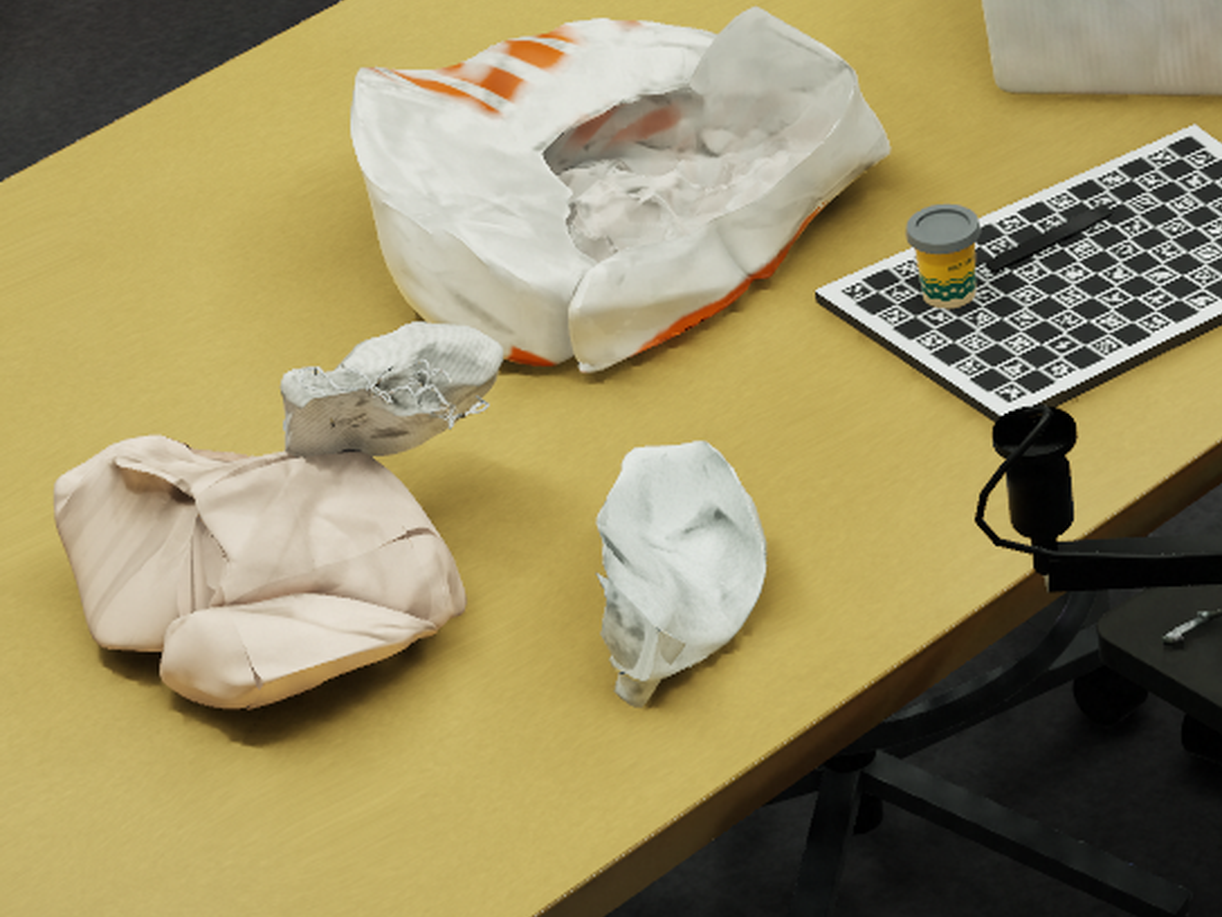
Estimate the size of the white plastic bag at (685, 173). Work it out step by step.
Physical span ≈ 35.7 cm
Opposite edges: (379, 241), (884, 130)
Apparent span = √((884 − 379)² + (241 − 130)²) = 517 px
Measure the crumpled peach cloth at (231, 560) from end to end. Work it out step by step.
Physical span ≈ 21.6 cm
Opposite edges: (83, 610), (415, 499)
Apparent span = √((415 − 83)² + (610 − 499)²) = 350 px
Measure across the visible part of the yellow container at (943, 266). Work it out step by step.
Physical span ≈ 6.8 cm
Opposite edges: (943, 205), (943, 307)
Apparent span = 307 − 205 = 102 px
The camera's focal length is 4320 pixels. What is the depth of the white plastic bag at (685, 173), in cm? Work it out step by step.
Depth = focal length × physical span / apparent span = 4320 × 35.7 / 517 = 298.3 cm
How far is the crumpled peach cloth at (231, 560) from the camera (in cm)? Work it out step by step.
Depth = focal length × physical span / apparent span = 4320 × 21.6 / 350 = 266.6 cm
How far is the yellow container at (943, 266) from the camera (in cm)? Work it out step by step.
Depth = focal length × physical span / apparent span = 4320 × 6.8 / 102 = 288.0 cm
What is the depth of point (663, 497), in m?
2.673
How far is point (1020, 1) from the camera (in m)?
3.049
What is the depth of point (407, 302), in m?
2.926
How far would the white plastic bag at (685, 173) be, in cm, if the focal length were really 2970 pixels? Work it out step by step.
Depth = focal length × physical span / apparent span = 2970 × 35.7 / 517 = 205.1 cm
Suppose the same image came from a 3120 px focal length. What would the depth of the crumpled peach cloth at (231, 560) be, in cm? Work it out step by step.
Depth = focal length × physical span / apparent span = 3120 × 21.6 / 350 = 192.5 cm
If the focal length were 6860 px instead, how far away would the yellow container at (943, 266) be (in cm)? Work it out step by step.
Depth = focal length × physical span / apparent span = 6860 × 6.8 / 102 = 457.3 cm
